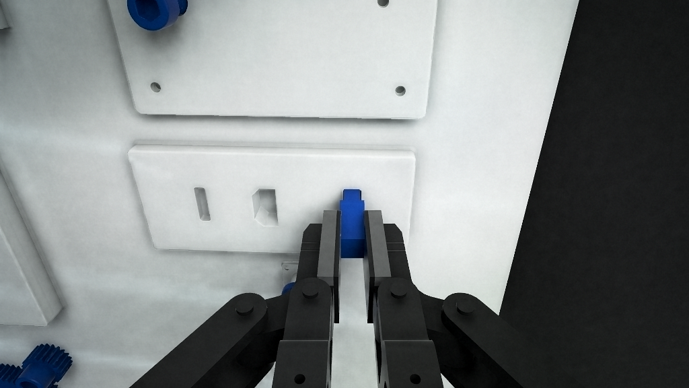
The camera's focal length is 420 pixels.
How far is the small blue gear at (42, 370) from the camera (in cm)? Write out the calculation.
Actual size ~ 2.2 cm
Endpoints: (26, 357), (57, 382)
Size in the image = sqrt((57 - 26)**2 + (382 - 357)**2) = 40 px
Depth = focal length * actual size / size in the image = 420 * 2.2 / 40 = 23.1 cm
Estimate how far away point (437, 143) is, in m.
0.168
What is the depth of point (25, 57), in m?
0.159
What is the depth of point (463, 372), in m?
0.121
